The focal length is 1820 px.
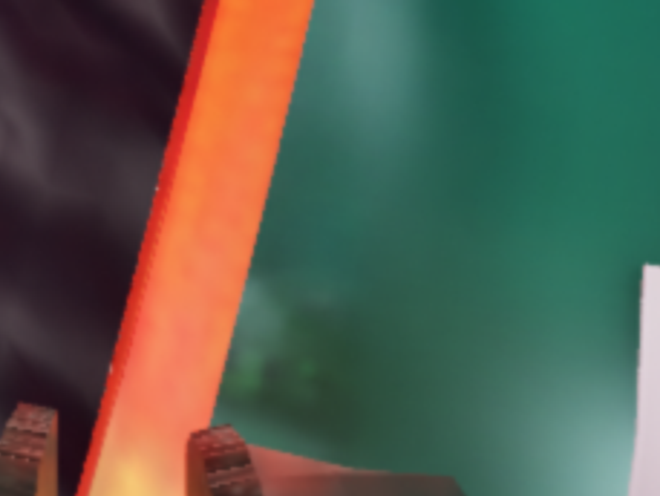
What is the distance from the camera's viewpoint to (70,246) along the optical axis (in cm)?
22.3

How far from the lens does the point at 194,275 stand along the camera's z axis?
179 mm

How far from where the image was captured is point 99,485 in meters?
0.173

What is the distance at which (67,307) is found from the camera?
0.219m

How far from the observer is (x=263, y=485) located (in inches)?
3.93
